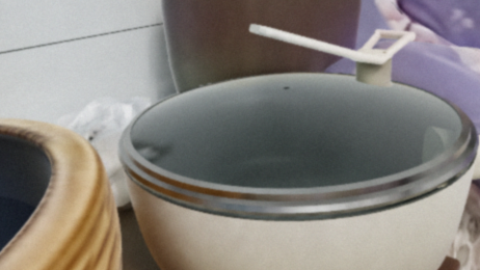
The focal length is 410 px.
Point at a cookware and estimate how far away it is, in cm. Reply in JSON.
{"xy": [347, 129], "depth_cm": 28.4}
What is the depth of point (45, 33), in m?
0.543
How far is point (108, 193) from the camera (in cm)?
23.3
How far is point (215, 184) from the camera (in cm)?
25.2
